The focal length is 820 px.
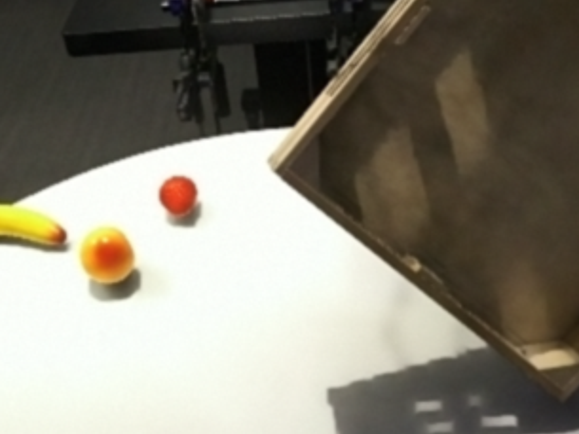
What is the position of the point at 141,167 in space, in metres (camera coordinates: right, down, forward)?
(-0.187, -0.062, 1.023)

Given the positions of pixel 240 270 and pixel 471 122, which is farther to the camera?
pixel 240 270

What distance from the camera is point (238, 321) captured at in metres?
0.802

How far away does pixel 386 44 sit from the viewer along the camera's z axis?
587 mm

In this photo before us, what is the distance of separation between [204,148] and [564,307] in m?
0.507

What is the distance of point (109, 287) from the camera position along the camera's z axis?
2.813ft

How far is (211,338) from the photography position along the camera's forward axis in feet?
2.584

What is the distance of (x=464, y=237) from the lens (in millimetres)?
676

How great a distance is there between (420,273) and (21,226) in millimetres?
491

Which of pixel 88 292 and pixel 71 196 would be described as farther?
pixel 71 196

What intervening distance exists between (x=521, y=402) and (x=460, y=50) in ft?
0.973

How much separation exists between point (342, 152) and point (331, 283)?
8.54 inches

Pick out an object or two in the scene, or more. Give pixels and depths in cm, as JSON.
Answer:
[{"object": "round fruit", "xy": [112, 260], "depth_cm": 82.1}, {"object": "wooden box", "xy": [466, 143], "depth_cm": 65.9}]

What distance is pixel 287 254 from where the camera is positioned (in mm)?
871

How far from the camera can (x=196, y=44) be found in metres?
1.167

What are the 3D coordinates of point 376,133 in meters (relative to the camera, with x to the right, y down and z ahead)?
(0.067, -0.065, 0.649)

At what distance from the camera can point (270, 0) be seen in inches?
46.02
